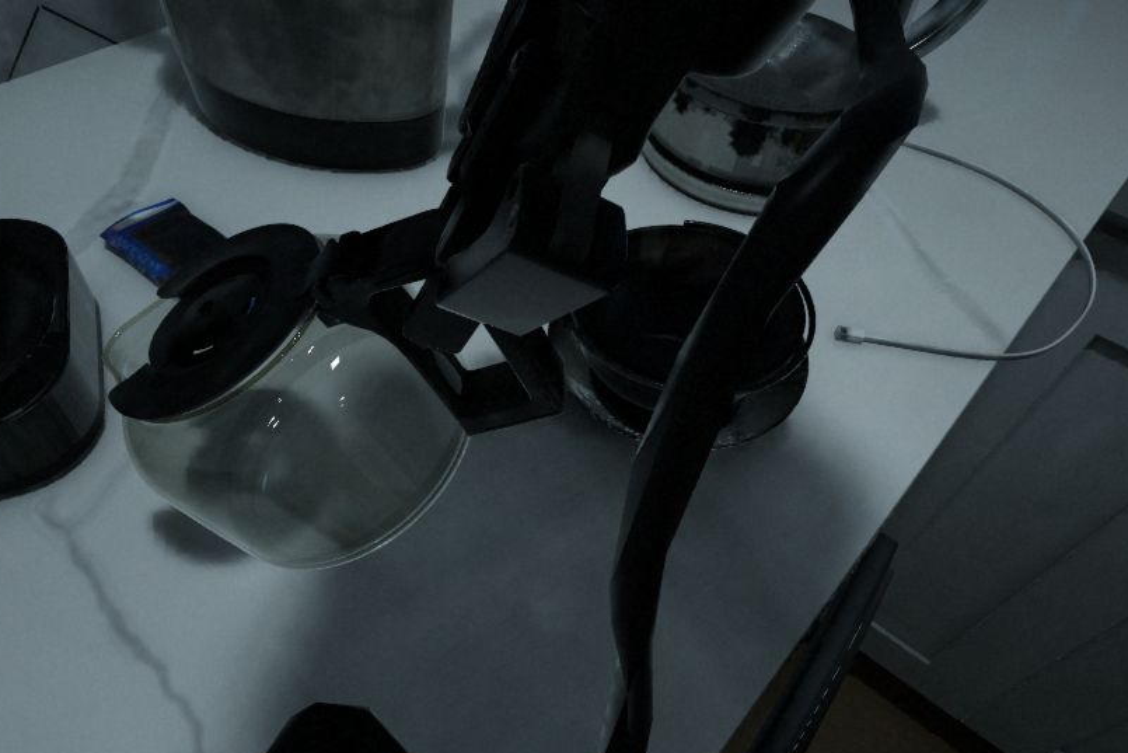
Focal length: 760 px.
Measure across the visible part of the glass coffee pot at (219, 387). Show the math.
Real span ≈ 13.3 cm
Edge pixels: (222, 241), (423, 514)
Span in the image = √((423 − 222)² + (514 − 241)²) = 339 px
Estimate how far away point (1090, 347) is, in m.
0.670
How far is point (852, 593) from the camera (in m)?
0.444
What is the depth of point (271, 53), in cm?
43.8
